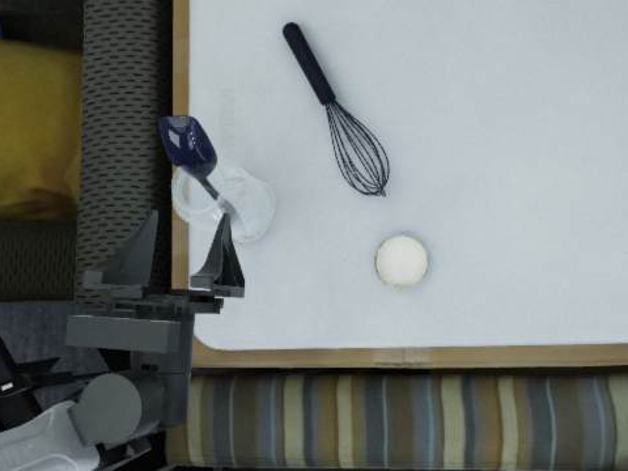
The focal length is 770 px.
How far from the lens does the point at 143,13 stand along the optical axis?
111.4 centimetres

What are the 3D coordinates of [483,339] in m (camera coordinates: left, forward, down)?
(-0.202, 0.911, 0.124)

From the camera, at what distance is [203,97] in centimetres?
102.3

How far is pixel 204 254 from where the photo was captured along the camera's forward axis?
0.997m

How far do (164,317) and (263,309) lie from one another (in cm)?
27.1

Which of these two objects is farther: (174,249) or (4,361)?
(174,249)

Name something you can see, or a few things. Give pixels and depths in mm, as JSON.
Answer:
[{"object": "dark blue spoon", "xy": [202, 161], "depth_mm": 799}, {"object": "whisk", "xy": [304, 62], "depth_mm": 970}]

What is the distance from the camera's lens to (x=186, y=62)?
1078 mm

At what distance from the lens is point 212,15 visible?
1035 millimetres

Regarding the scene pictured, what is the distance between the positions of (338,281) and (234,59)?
1.069ft

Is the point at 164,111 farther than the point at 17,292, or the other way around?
the point at 17,292

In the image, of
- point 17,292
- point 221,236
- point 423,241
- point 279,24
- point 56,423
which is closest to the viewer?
point 56,423

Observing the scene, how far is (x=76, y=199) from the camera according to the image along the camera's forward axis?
124.1 centimetres

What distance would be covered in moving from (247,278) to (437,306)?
24.2 centimetres

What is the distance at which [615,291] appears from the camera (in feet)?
2.906

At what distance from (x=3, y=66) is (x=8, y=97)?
5.1 cm

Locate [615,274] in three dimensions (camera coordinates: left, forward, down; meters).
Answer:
(-0.352, 0.888, 0.045)

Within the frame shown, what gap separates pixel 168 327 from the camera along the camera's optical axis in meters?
0.635
